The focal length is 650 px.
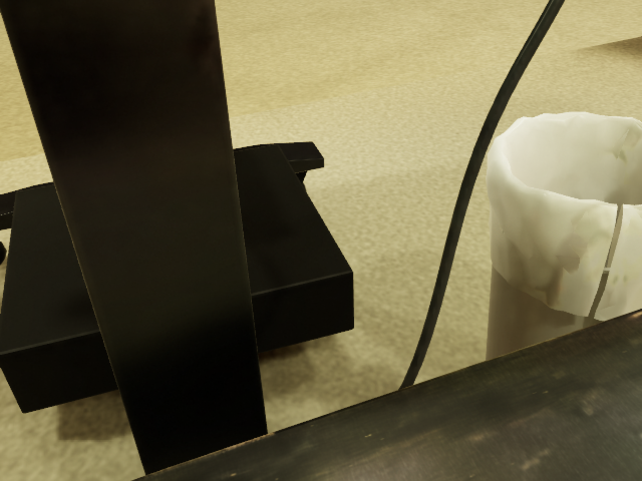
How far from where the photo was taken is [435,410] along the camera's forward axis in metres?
0.324

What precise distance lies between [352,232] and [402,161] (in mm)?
292

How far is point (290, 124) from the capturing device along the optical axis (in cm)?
154.0

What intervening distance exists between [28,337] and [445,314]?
1.869ft

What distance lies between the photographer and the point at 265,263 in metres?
0.823

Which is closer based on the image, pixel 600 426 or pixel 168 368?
pixel 600 426

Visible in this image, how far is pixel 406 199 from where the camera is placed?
1.247 metres

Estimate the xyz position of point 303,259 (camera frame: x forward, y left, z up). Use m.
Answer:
(0.826, 0.022, -0.024)

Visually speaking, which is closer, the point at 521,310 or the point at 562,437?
the point at 562,437

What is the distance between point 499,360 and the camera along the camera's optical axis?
0.351 m

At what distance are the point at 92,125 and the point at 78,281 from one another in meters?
0.509

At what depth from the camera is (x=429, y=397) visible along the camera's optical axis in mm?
331

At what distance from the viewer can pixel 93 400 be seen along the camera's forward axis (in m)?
0.844

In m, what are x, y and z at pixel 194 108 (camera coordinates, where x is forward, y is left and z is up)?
(0.357, 0.070, 0.073)

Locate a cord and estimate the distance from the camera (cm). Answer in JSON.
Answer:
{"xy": [413, 369], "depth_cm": 43.8}

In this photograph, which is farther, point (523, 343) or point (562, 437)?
point (523, 343)

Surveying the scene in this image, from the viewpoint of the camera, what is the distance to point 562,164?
0.738 meters

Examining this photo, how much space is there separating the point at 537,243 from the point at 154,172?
1.250 feet
